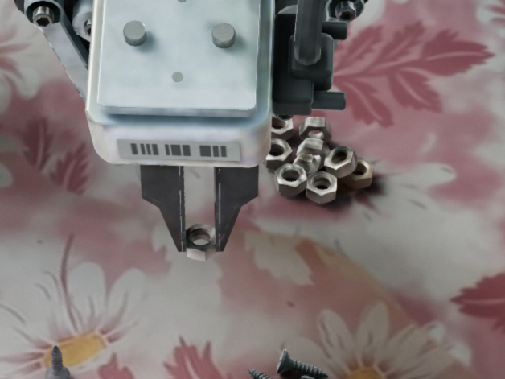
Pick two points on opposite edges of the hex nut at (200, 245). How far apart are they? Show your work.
True size ≈ 1.2 cm
Edge pixels: (200, 223), (200, 260)
Apparent size = 260 - 223 = 37 px
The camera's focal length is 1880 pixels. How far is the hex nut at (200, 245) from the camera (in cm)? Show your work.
Depth = focal length * true size / apparent size = 1880 * 1.2 / 37 = 61.0 cm
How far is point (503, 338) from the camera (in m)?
0.617
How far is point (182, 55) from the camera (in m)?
0.423
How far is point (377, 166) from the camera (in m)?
0.666
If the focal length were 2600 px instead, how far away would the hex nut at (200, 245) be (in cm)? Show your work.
Depth = focal length * true size / apparent size = 2600 * 1.2 / 37 = 84.3 cm
